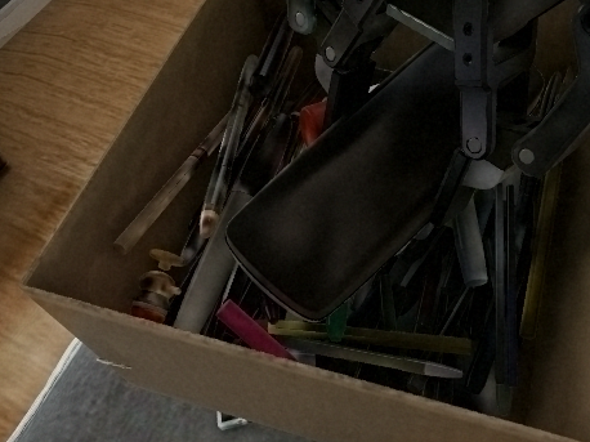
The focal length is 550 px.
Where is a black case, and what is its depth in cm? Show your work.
Position in the image: (293, 237)
Endpoints: (322, 134), (415, 234)
Size in the image = √((415 - 322)² + (234 - 134)²) = 137 px
Actual size ≈ 5.7 cm
Depth = focal length × actual size / size in the image = 550 × 5.7 / 137 = 22.9 cm
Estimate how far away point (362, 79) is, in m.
0.237
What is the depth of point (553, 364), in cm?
23.6
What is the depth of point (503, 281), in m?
0.247
